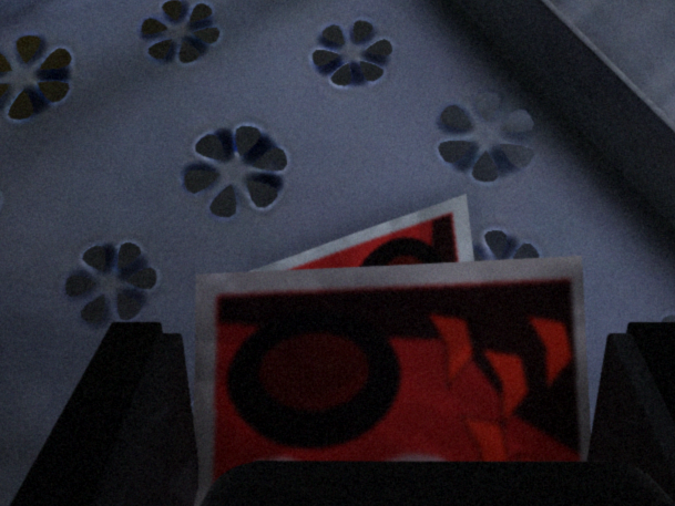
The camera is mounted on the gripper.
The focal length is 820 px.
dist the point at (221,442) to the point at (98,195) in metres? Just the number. 0.118
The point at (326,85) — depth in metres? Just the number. 0.232
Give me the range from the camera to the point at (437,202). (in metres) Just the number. 0.218
